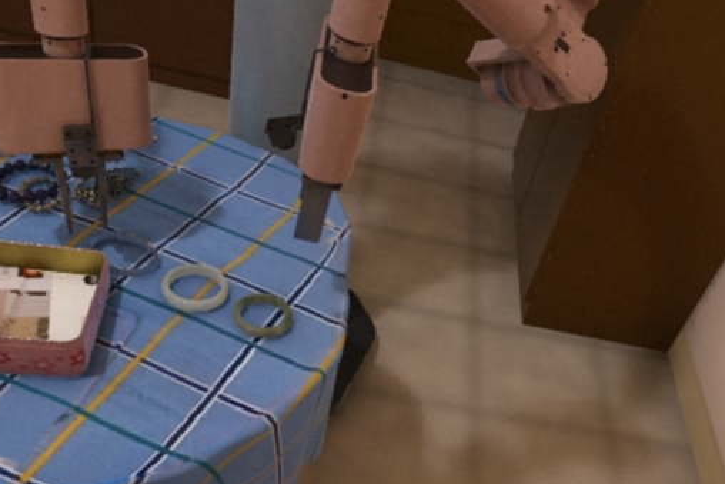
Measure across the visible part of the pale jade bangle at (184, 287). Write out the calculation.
Real span ≈ 7.1 cm
Edges: (161, 287), (227, 287)
Apparent span = 227 - 161 = 66 px
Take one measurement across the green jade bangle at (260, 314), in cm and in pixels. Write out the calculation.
Real span ≈ 6.5 cm
Edges: (232, 314), (292, 314)
Apparent span = 292 - 232 = 60 px
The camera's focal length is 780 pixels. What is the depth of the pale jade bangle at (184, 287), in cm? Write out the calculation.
Depth = focal length · real span / apparent span = 780 · 7.1 / 66 = 83.9 cm
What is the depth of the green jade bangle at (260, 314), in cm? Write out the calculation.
Depth = focal length · real span / apparent span = 780 · 6.5 / 60 = 84.5 cm
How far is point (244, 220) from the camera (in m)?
1.00
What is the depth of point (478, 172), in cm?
238.6
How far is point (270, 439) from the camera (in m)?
0.81
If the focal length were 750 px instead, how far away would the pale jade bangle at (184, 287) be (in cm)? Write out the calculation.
Depth = focal length · real span / apparent span = 750 · 7.1 / 66 = 80.7 cm
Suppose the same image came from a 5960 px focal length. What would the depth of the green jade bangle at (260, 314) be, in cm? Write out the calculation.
Depth = focal length · real span / apparent span = 5960 · 6.5 / 60 = 645.7 cm
